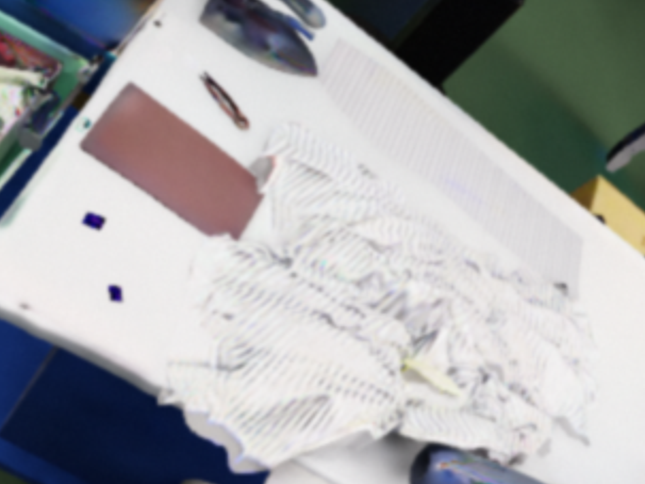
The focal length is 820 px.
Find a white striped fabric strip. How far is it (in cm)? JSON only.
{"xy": [397, 101], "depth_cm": 147.3}
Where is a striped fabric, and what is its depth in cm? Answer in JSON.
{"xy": [345, 210], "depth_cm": 126.4}
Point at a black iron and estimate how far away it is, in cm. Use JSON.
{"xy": [230, 11], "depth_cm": 127.4}
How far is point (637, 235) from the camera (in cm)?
234.4
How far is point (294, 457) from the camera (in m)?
1.119
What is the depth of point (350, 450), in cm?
116.8
